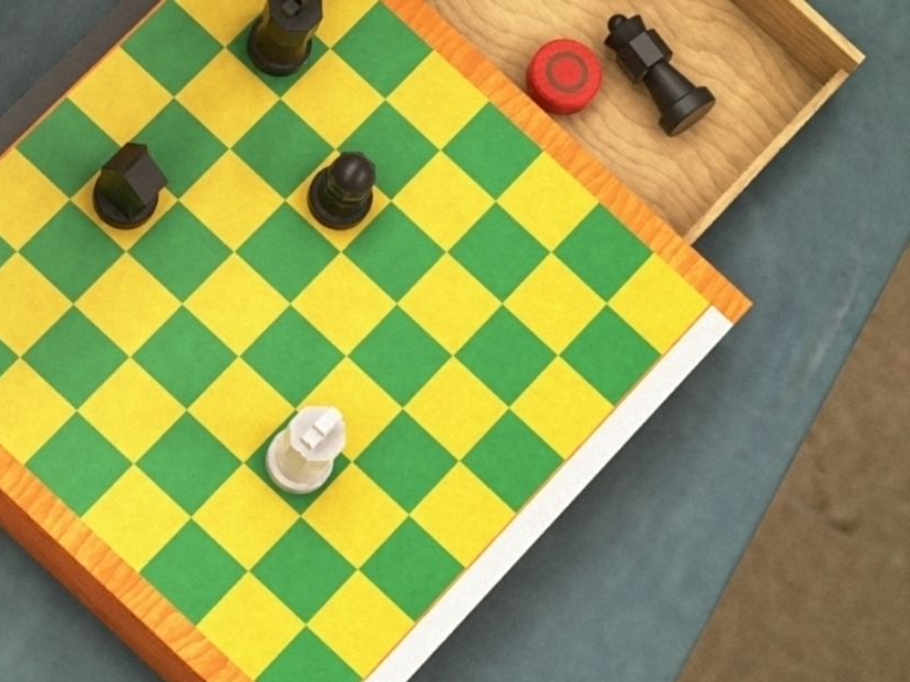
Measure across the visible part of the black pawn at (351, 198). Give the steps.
Actual span ≈ 2.2 cm
Endpoints: (322, 169), (367, 214)
Span in pixels = √((367 − 322)² + (214 − 169)²) = 64 px
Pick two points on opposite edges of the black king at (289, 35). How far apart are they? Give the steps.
Actual span ≈ 2.1 cm
Endpoints: (253, 23), (311, 43)
Span in pixels = √((311 − 253)² + (43 − 23)²) = 61 px
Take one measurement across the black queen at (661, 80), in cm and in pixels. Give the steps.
Actual span ≈ 4.9 cm
Endpoints: (611, 16), (695, 122)
Span in pixels = √((695 − 611)² + (122 − 16)²) = 135 px
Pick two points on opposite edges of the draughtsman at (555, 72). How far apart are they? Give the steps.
Actual span ≈ 2.6 cm
Endpoints: (533, 57), (593, 97)
Span in pixels = √((593 − 533)² + (97 − 57)²) = 72 px
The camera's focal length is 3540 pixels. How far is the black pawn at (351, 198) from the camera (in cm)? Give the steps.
Depth = focal length × actual span ÷ span in pixels = 3540 × 2.2 ÷ 64 = 121.7 cm
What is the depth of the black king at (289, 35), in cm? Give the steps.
Depth = focal length × actual span ÷ span in pixels = 3540 × 2.1 ÷ 61 = 121.9 cm
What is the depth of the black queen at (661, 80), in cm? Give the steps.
Depth = focal length × actual span ÷ span in pixels = 3540 × 4.9 ÷ 135 = 128.5 cm
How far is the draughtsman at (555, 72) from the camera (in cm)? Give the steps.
Depth = focal length × actual span ÷ span in pixels = 3540 × 2.6 ÷ 72 = 127.8 cm
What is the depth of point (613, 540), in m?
1.240
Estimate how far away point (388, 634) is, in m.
1.173
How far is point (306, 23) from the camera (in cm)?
118.3
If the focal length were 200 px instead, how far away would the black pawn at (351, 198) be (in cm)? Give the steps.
Depth = focal length × actual span ÷ span in pixels = 200 × 2.2 ÷ 64 = 6.9 cm
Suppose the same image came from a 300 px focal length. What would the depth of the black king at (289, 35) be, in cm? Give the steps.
Depth = focal length × actual span ÷ span in pixels = 300 × 2.1 ÷ 61 = 10.3 cm
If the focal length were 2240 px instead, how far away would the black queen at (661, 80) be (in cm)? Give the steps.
Depth = focal length × actual span ÷ span in pixels = 2240 × 4.9 ÷ 135 = 81.3 cm
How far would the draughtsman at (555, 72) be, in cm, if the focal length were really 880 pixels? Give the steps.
Depth = focal length × actual span ÷ span in pixels = 880 × 2.6 ÷ 72 = 31.8 cm
